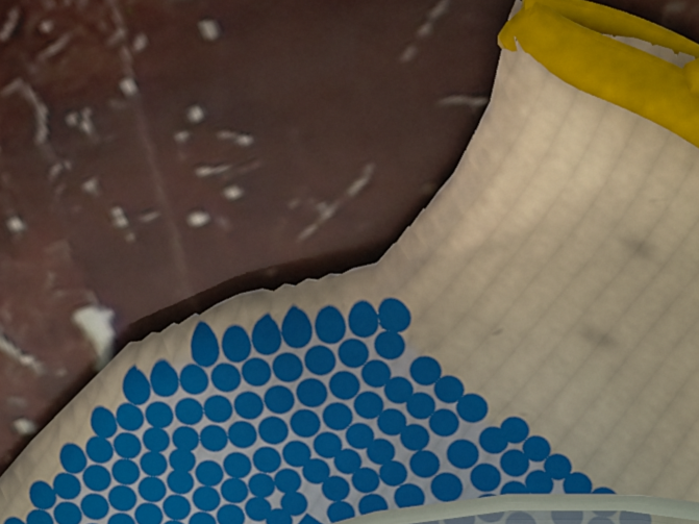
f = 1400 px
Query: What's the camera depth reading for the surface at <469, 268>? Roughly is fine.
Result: 17cm
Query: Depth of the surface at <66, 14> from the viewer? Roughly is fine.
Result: 18cm
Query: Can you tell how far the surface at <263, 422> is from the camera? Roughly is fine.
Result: 18cm
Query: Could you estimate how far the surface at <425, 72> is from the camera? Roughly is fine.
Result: 17cm
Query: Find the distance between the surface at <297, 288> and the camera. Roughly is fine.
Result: 18cm
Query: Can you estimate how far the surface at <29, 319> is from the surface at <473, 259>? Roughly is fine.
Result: 6cm
